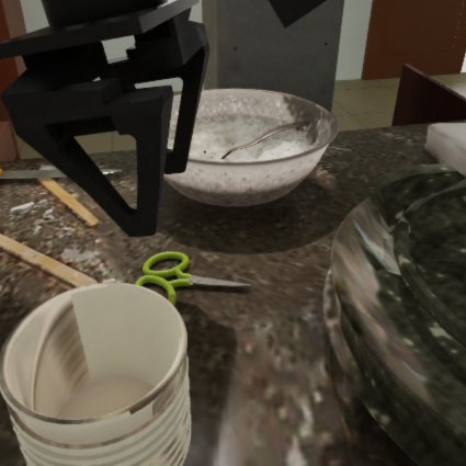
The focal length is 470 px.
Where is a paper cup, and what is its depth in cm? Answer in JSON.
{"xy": [101, 382], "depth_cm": 19.4}
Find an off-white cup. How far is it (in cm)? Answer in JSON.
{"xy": [72, 451], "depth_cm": 13.5}
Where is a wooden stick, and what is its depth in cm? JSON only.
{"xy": [57, 268], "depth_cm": 33.8}
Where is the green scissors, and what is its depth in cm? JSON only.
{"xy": [180, 282], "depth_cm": 31.9}
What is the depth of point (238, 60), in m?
0.69
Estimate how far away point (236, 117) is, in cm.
50.5
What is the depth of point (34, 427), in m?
0.14
